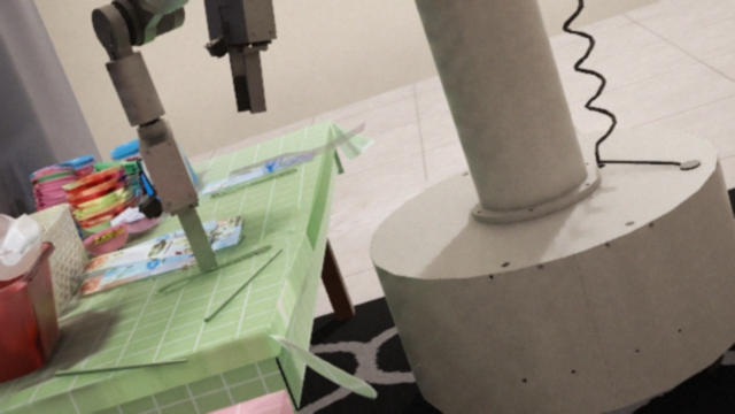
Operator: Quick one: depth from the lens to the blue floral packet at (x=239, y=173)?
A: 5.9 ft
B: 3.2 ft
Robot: A
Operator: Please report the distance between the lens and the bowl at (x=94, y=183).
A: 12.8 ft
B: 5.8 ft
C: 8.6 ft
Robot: B
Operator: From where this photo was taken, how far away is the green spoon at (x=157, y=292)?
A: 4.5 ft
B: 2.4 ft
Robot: A
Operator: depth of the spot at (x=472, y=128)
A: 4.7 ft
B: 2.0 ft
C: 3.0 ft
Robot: A
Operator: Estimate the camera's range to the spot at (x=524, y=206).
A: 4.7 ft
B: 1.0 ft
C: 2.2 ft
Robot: A
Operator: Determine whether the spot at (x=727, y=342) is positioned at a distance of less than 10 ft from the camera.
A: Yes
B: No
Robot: A
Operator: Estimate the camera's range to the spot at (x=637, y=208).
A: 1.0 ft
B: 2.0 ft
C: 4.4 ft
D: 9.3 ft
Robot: C
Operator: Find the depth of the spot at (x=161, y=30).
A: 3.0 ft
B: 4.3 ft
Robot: B
